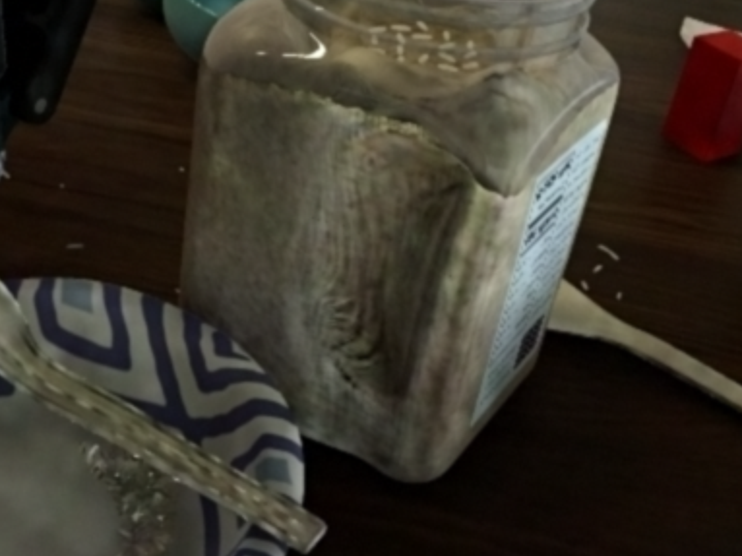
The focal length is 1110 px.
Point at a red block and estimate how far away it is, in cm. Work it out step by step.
Position in the image: (739, 80)
Opposite edges: (693, 155), (739, 35)
Size in pixels = √((739 - 693)² + (155 - 35)²) = 129 px
True size ≈ 6.3 cm
Depth = focal length × true size / size in pixels = 1110 × 6.3 / 129 = 54.2 cm
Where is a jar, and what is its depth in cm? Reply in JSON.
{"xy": [508, 84], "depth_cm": 28.2}
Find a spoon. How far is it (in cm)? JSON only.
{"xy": [580, 316], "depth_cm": 41.5}
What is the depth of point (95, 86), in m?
0.522
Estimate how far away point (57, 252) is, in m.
0.407
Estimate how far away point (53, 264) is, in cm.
40.0
